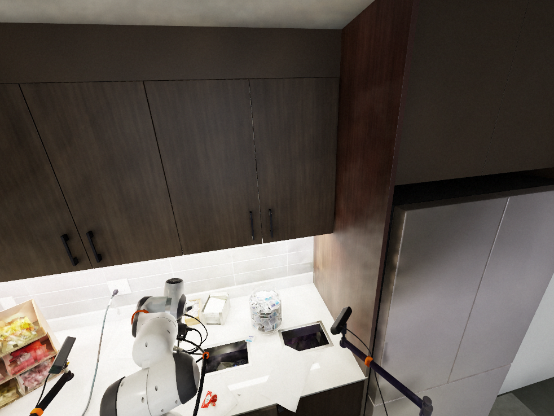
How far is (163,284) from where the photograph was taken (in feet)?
5.07

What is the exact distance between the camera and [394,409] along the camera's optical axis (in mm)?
1225

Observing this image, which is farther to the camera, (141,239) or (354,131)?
(141,239)

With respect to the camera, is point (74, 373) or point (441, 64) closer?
point (441, 64)

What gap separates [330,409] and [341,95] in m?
1.57

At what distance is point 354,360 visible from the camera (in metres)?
1.20

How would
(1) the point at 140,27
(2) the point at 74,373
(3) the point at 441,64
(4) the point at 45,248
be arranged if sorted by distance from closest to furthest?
(3) the point at 441,64 → (1) the point at 140,27 → (4) the point at 45,248 → (2) the point at 74,373

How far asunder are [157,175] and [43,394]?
4.165ft

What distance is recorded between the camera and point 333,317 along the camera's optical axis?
145.5cm

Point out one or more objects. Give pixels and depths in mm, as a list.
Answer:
- wall cabinet door (131, 222): 1048 mm
- white paper sheet (293, 363): 1201 mm

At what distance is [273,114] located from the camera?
1.03 m

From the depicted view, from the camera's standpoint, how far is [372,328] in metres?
1.01

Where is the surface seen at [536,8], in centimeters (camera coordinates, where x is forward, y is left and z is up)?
(77.7, -88.3, 67.8)

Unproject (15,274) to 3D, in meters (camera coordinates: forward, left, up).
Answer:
(1.013, 1.193, -0.301)

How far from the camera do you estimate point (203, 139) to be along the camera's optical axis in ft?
3.28

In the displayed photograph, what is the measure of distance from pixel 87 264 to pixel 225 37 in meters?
1.19

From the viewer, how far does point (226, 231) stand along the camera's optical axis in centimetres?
116.2

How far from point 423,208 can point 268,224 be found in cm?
69.8
